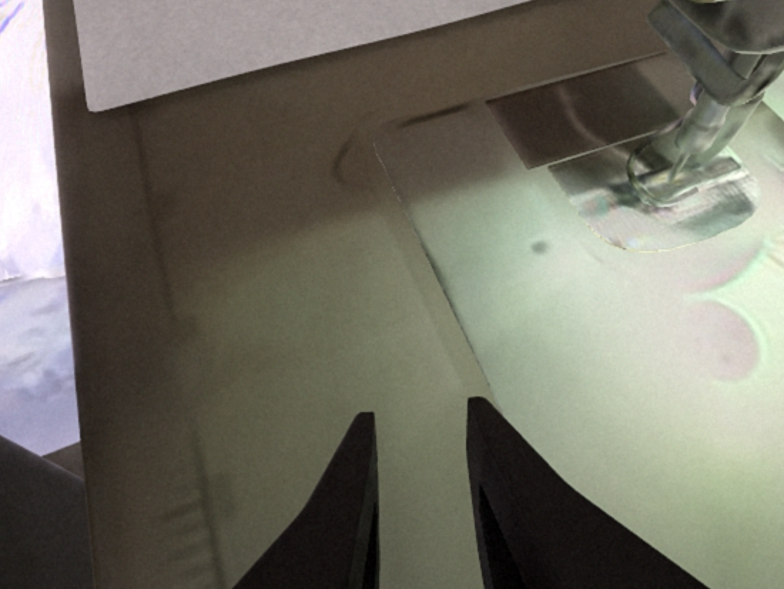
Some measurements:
alignment offset from the gripper axis to point (268, 36) - left 5.2 centimeters, up 4.4 centimeters
the sewing machine slide plate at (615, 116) sideways distance from gripper - right 8.1 centimeters
lateral move to align with point (599, 425) - right 5.2 centimeters
fingertips to the sewing machine slide plate along approach axis - 14.1 centimeters
point (268, 36) camera distance - 24.8 centimeters
